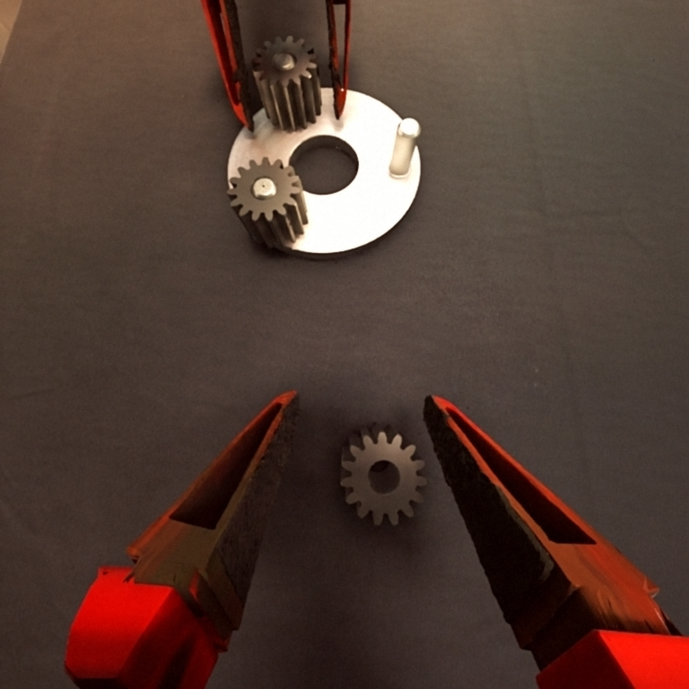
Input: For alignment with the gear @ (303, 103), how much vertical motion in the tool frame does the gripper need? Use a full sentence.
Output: In the wrist camera image, the vertical offset of the gear @ (303, 103) from the gripper's pointing line is 0.158 metres up.
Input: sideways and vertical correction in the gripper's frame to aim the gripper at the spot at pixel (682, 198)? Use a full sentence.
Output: To center the spot at pixel (682, 198) on the tool axis, the gripper moves 0.235 metres right and 0.101 metres up.
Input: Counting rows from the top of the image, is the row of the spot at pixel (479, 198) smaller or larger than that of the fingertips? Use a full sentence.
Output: The row number is smaller for the spot at pixel (479, 198).
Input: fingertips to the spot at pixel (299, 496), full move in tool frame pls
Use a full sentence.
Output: Your fingertips get to the spot at pixel (299, 496) if you move the hand 0.033 metres left, 0.067 metres down and 0.005 metres forward.
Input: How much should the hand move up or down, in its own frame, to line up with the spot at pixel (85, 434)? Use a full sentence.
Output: In the wrist camera image, the vertical offset of the spot at pixel (85, 434) from the gripper's pointing line is 0.038 metres down.
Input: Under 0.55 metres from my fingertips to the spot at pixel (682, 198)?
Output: yep
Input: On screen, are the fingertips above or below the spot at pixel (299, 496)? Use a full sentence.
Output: The fingertips appear above the spot at pixel (299, 496) in the photo.
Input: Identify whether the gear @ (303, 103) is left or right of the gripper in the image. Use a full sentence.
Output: To bring the tool in line with the gear @ (303, 103), nudge it left.
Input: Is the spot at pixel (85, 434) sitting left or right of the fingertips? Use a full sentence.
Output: With the gripper as reference, the spot at pixel (85, 434) sits to the left.
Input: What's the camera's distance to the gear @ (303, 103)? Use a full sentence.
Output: From where the picture was taken, the gear @ (303, 103) is about 0.144 metres away.
